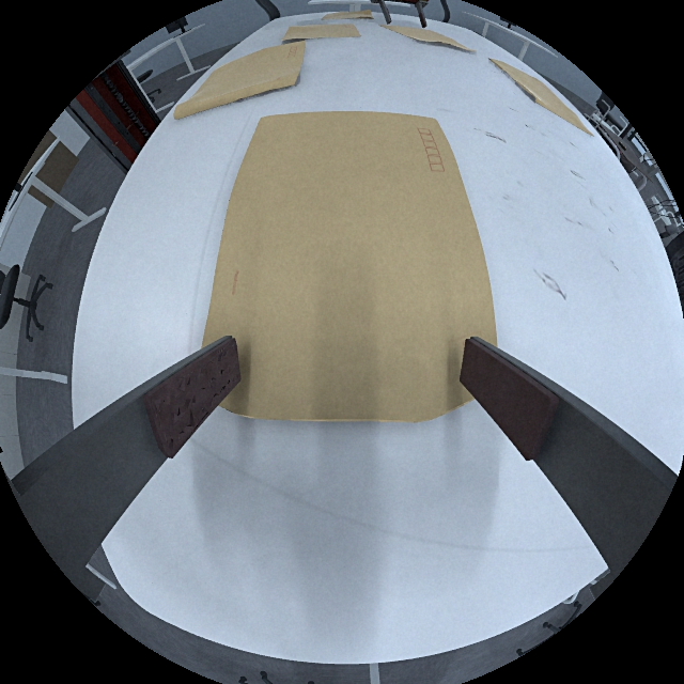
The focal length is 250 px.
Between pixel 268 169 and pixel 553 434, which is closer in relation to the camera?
pixel 553 434

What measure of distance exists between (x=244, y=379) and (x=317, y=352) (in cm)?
3.8

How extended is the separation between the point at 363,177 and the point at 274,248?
7.5 centimetres

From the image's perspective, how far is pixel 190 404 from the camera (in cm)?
6.3

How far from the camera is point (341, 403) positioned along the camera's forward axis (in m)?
0.111

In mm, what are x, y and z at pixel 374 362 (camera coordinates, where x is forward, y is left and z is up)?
(115, -15, -10)

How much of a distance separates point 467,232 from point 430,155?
0.073m

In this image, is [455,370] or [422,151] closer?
[455,370]

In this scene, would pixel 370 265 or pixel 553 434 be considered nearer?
pixel 553 434

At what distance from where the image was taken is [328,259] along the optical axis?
0.420 feet

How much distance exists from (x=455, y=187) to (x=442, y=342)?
111 millimetres

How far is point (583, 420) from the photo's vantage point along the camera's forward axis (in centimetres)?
3.4

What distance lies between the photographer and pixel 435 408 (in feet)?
0.369

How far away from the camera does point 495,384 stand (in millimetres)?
70

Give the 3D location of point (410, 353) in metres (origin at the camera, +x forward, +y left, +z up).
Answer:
(0.117, -0.033, -0.005)

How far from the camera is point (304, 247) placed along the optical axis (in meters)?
0.130

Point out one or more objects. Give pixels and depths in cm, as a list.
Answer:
- tan envelope [328,284]: 12.5 cm

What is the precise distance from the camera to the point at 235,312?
122mm
